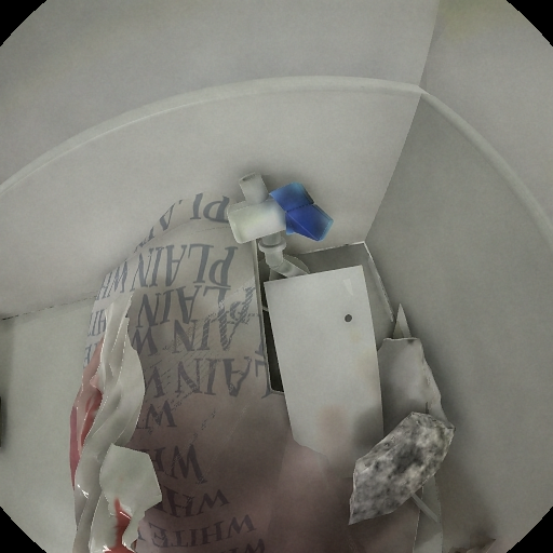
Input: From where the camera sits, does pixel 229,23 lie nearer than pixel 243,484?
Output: yes
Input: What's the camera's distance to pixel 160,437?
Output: About 0.125m.
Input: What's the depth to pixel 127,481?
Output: Maybe 0.049m.
